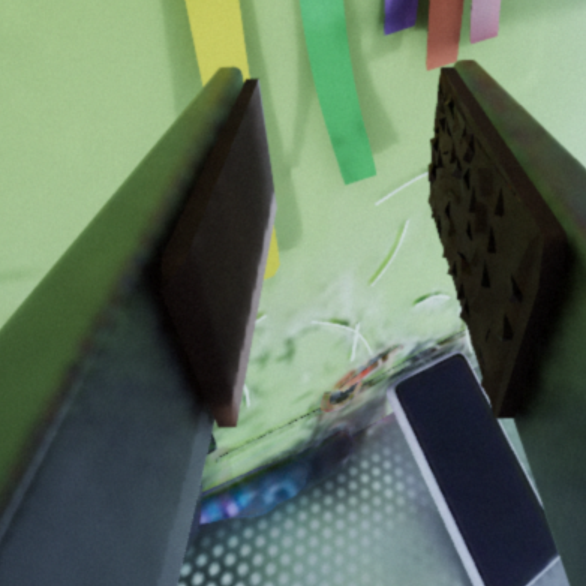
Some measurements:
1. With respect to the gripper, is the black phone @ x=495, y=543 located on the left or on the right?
right
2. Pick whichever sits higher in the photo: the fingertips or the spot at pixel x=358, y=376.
the fingertips
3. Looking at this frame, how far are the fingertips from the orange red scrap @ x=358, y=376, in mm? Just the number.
262
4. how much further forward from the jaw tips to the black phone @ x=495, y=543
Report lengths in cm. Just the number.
6
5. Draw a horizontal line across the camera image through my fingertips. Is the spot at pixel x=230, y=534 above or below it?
below
